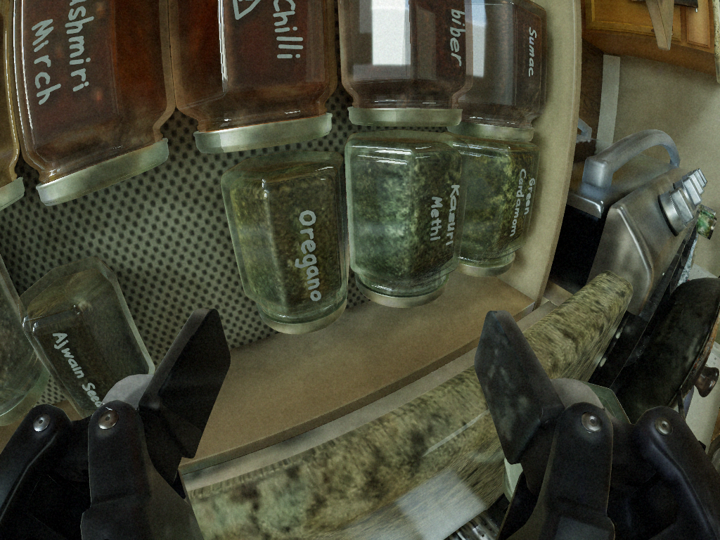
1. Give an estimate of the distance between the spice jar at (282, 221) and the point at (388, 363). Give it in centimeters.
12.1 centimeters or so.
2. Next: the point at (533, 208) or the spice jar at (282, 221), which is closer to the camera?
The spice jar at (282, 221) is the nearer one.
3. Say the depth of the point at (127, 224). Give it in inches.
Looks like 5.9 inches.
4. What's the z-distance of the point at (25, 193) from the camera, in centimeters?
The point at (25, 193) sits about 10.6 centimeters away.
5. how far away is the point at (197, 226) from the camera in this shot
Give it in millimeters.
173 millimeters.
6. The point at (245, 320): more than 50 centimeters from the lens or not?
no
